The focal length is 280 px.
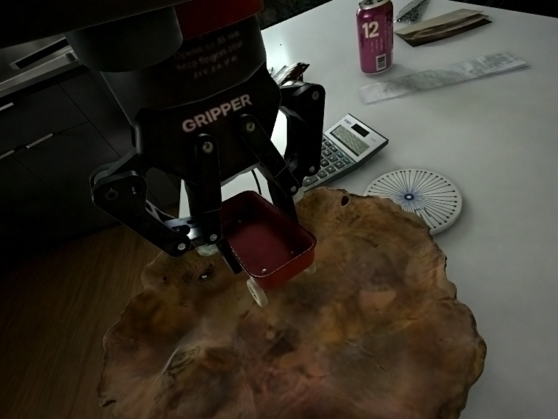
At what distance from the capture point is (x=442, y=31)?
0.585m

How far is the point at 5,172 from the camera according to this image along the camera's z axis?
1.341m

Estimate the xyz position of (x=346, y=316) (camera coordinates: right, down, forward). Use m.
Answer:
(0.060, 0.096, 0.248)

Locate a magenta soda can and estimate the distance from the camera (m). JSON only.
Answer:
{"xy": [368, 22], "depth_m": 0.506}

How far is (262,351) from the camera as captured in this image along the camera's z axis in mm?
249

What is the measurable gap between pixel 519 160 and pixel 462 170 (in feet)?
0.197

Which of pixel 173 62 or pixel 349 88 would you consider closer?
pixel 173 62

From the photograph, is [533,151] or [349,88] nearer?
[533,151]

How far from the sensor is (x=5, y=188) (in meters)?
1.401

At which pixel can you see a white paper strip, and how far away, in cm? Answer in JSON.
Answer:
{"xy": [502, 63], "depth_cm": 46.3}

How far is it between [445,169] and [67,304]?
1.784 meters

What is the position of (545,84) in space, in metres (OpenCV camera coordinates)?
(0.385, -0.181, 0.401)

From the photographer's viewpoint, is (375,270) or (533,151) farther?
(533,151)

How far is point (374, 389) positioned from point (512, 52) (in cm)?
59.7

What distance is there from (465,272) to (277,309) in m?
0.180

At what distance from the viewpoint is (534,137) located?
340 millimetres

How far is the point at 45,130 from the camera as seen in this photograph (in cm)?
122.7

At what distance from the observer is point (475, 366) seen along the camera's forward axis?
16.6cm

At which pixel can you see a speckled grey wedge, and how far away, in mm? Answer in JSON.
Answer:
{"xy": [416, 12], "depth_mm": 712}

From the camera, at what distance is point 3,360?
131.2 cm
